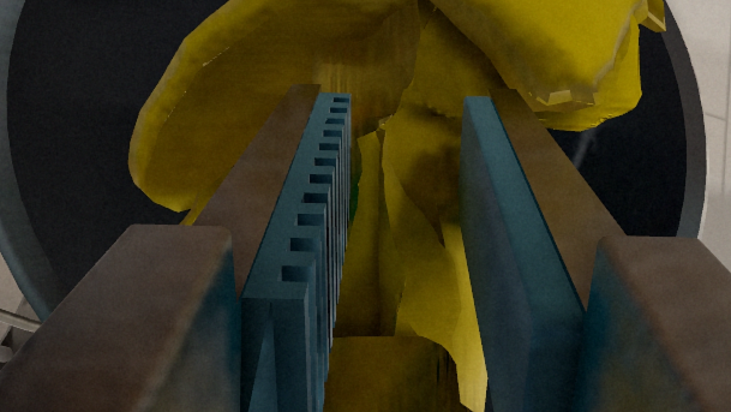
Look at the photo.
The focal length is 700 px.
1. Which one is closer up, the point at [429, 220] or the point at [246, 52]?
the point at [429, 220]
2. Which one is closer up, the point at [357, 16] or the point at [58, 246]?
the point at [357, 16]
3. Which one is closer up, the point at [42, 233] or the point at [402, 279]?
the point at [402, 279]
